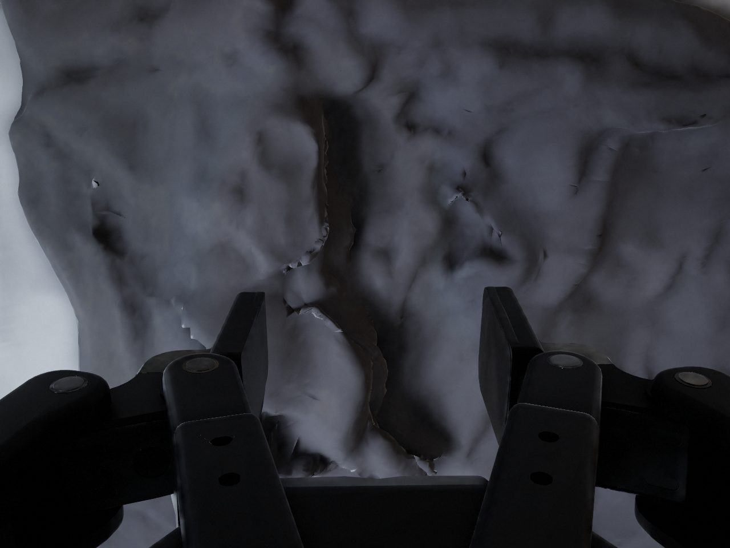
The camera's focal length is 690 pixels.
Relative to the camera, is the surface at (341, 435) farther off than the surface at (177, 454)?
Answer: Yes.
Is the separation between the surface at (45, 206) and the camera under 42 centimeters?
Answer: Yes.
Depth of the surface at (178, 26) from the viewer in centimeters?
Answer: 23.6 centimeters.
